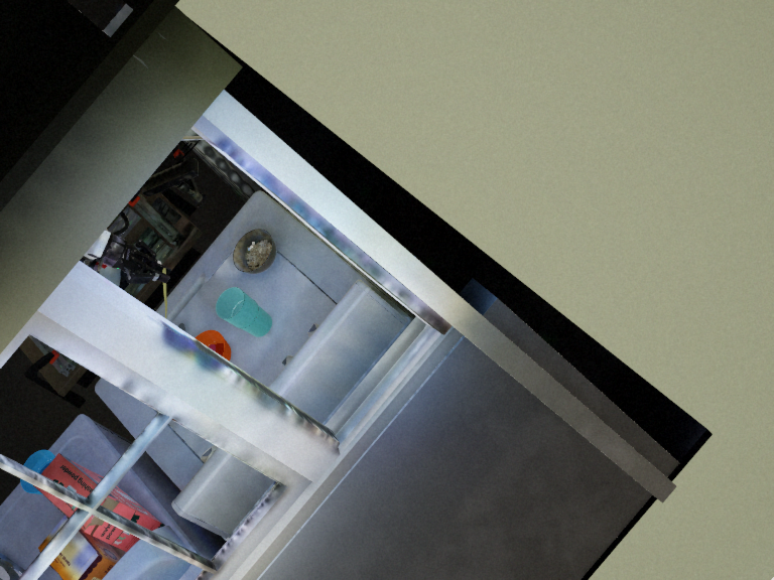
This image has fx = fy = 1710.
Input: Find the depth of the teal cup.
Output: 4.24 m
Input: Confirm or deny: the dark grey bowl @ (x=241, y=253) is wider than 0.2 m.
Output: no
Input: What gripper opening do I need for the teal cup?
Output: 0.08 m
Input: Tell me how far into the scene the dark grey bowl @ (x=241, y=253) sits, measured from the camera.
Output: 4.37 m
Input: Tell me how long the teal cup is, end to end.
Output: 0.15 m
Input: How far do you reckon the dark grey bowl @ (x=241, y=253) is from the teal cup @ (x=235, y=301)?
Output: 0.18 m
